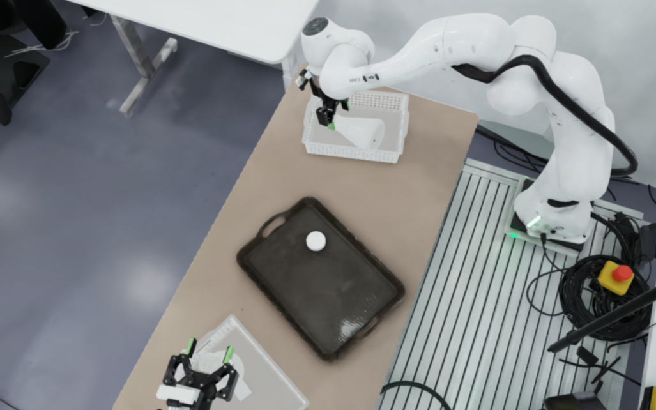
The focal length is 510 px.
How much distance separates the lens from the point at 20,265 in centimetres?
235.7

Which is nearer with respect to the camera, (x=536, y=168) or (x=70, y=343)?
(x=70, y=343)

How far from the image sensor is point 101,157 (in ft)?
8.555

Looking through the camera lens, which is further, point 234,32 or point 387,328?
point 234,32

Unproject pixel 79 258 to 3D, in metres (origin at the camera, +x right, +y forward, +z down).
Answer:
(-1.193, 2.367, 0.259)

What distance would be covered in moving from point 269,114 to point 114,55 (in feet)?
3.404

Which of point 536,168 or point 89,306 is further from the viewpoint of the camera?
point 536,168

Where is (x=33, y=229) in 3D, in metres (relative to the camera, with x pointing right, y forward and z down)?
(-1.463, 2.438, 0.122)

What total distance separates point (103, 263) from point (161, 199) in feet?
1.346

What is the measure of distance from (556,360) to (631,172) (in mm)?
543

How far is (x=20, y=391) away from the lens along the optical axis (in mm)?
2113

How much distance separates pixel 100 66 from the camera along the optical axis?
287.2 centimetres

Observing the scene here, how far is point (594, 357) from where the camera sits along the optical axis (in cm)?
140.1

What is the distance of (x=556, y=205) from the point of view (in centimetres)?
140.6

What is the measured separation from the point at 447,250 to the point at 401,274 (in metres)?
0.249

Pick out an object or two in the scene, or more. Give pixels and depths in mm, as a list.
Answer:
- dark brown serving tray [341, 299]: 1343 mm
- emergency stop button [612, 281]: 1436 mm
- white conical flask [361, 133]: 1461 mm

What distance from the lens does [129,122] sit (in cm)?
269.7

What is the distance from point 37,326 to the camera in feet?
7.324
